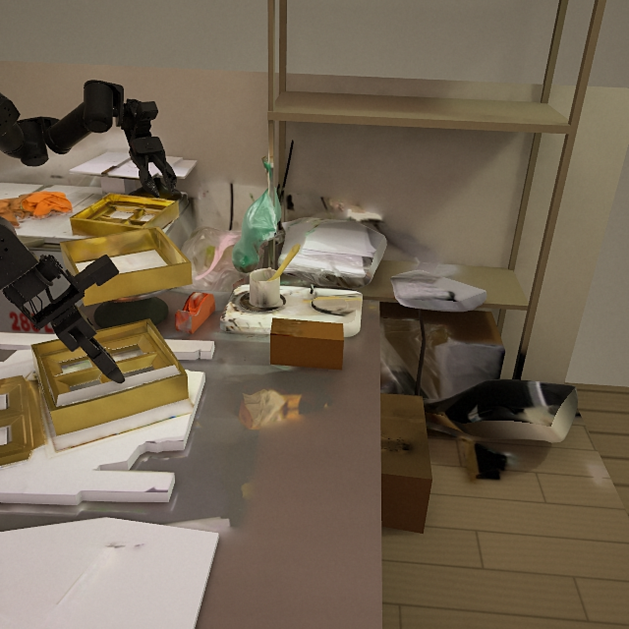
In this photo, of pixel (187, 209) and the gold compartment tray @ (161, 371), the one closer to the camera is the gold compartment tray @ (161, 371).
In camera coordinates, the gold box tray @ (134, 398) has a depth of 1.23 meters.
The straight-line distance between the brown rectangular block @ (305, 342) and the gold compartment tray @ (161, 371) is 0.34 meters.
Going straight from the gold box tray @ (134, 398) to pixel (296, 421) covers 0.32 meters.
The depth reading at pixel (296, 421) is 1.28 meters.
